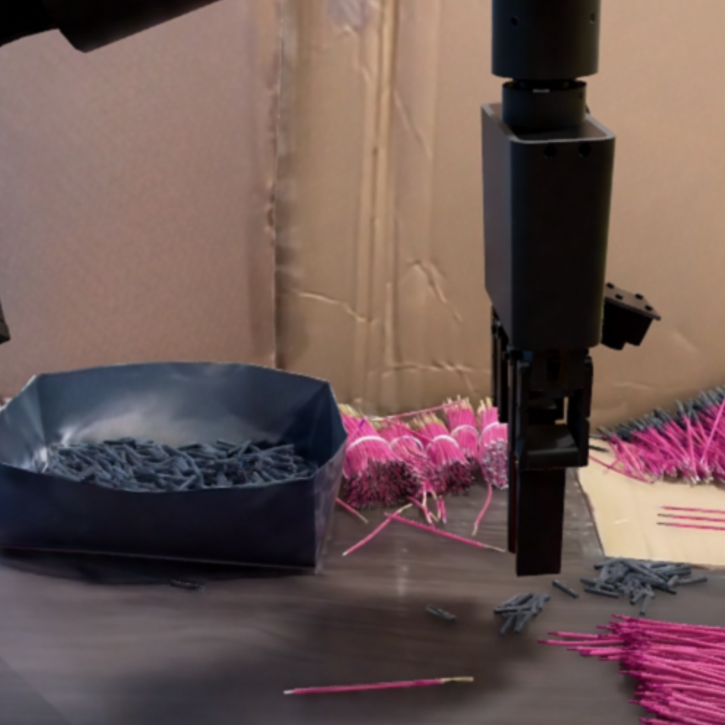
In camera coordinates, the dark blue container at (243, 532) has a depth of 25.3 inches.
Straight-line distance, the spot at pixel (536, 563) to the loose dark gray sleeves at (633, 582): 4.3 inches.
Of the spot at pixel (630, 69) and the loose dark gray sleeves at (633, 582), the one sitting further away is the spot at pixel (630, 69).
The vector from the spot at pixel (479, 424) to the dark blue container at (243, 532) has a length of 10.7 inches.
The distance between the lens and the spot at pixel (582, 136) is 17.8 inches.
